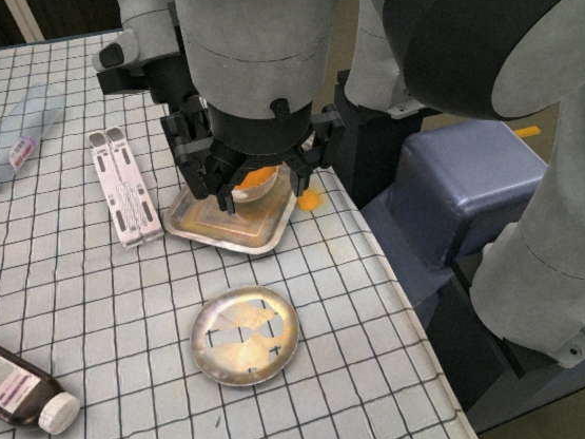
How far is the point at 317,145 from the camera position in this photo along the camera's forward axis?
40.4cm

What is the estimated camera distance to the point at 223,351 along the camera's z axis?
0.559 metres

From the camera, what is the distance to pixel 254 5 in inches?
8.05

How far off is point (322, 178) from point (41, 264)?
44.7cm

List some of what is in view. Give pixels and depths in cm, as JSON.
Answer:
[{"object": "round metal plate", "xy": [253, 354], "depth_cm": 55.6}, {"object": "clear bottle", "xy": [1, 152], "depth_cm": 73.4}, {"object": "white folded laptop stand", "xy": [132, 188], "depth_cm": 72.3}, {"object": "dark brown bottle", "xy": [31, 386], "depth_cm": 50.2}]

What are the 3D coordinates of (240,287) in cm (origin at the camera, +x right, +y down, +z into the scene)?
(-7.1, 9.4, 61.1)

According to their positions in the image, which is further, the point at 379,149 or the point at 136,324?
the point at 379,149

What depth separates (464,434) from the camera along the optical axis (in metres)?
0.489

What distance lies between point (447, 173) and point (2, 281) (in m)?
0.687

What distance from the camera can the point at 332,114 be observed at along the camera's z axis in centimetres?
36.0

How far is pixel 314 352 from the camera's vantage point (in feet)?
1.817

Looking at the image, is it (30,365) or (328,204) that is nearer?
(30,365)

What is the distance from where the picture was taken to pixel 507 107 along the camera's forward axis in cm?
17.4

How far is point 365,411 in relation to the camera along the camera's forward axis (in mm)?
507

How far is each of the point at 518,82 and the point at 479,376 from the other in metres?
0.546

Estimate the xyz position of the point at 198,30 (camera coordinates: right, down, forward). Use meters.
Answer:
(-0.048, -0.096, 0.227)

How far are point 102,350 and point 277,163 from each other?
0.365 meters

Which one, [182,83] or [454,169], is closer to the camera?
[182,83]
